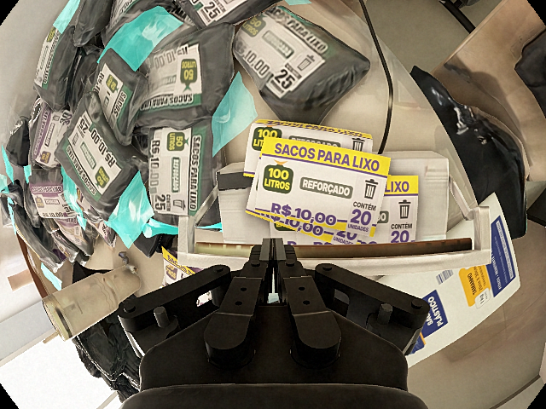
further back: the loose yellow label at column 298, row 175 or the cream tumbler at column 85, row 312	The cream tumbler.
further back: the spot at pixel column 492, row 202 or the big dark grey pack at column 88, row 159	The big dark grey pack at column 88, row 159.
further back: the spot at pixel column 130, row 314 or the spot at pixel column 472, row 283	The spot at pixel column 472, row 283.
